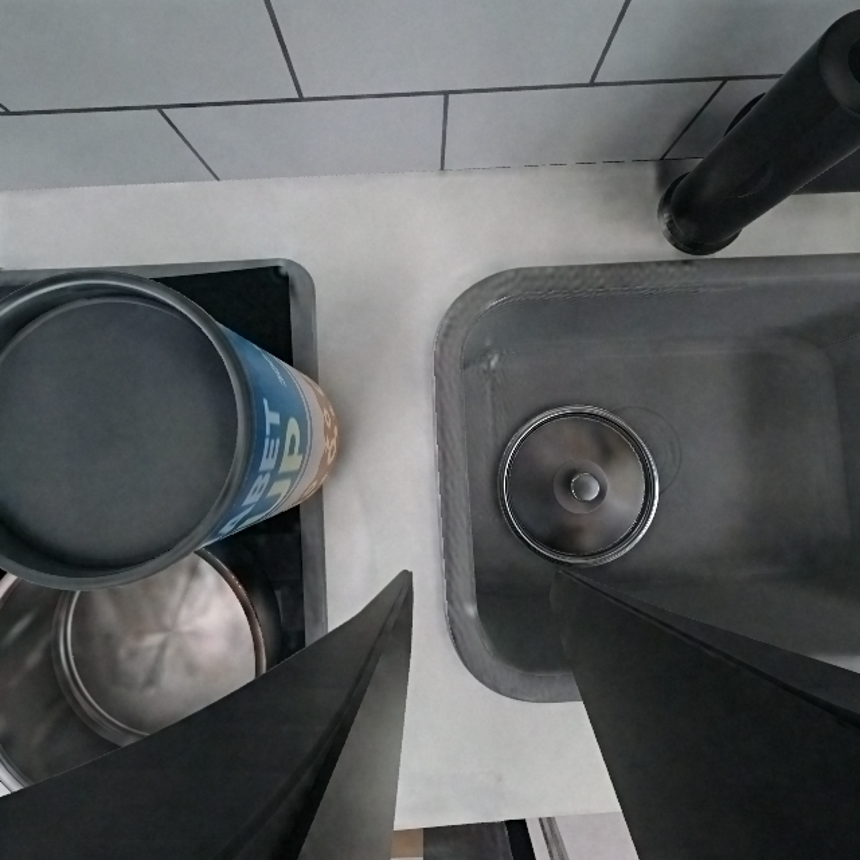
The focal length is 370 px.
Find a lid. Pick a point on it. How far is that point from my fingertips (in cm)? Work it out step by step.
Where the fingertips would meet: pixel (482, 582), depth ≈ 9.8 cm
Lid: pixel (594, 513), depth ≈ 21.6 cm
Forward = object depth - fingertip depth = 21.6 - 9.8 = 11.8 cm
Right of the fingertips ≈ 8.2 cm
Down from the fingertips ≈ 0.9 cm
Distance = √(forward² + right² + down²) = √(11.8² + 8.2² + 0.9²) = 14.4 cm
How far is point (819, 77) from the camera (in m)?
0.099
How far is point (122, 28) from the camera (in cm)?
10.4
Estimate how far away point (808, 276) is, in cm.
15.8
